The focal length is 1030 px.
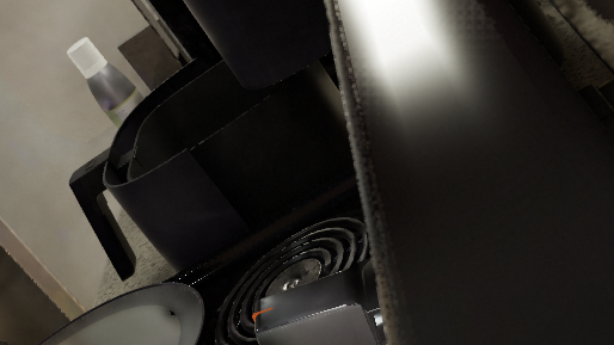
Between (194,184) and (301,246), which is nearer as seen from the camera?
(301,246)

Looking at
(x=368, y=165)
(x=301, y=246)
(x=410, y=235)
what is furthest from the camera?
(x=301, y=246)

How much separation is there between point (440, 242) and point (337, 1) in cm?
13.9

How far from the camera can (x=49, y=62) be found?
175.9cm

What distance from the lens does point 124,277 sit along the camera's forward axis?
108.3cm

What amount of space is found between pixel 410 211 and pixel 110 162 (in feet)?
2.92

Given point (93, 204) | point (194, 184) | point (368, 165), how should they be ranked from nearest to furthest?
point (368, 165) → point (194, 184) → point (93, 204)

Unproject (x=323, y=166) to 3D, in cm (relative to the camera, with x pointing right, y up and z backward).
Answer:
(1.5, 0.5, -95.4)

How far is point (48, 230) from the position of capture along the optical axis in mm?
1898

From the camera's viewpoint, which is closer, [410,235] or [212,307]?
[410,235]

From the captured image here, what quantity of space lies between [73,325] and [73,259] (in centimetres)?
98.9

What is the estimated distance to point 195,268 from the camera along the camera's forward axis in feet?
3.04

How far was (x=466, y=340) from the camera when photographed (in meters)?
0.13

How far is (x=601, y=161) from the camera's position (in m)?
0.14

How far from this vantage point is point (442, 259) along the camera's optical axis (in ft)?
0.48

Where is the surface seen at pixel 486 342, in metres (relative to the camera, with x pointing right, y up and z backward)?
(0.022, -0.021, -0.126)

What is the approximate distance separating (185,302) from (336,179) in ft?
0.56

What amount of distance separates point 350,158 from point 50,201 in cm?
104.0

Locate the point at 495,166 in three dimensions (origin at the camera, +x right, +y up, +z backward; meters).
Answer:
(0.029, 0.001, -0.159)

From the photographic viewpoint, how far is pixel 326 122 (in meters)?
0.95

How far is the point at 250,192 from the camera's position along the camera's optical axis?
957 mm

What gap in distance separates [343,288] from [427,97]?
0.06 meters
